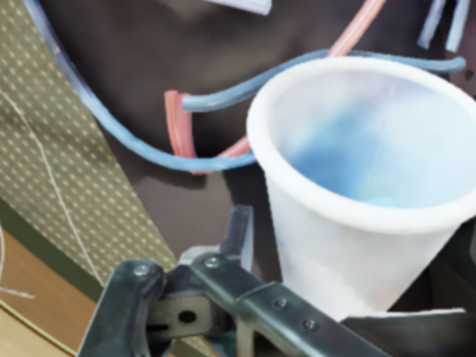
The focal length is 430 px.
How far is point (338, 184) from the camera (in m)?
0.197
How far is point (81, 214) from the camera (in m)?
0.898
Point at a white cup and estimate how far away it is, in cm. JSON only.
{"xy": [422, 133], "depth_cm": 17.0}
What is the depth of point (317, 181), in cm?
19.2
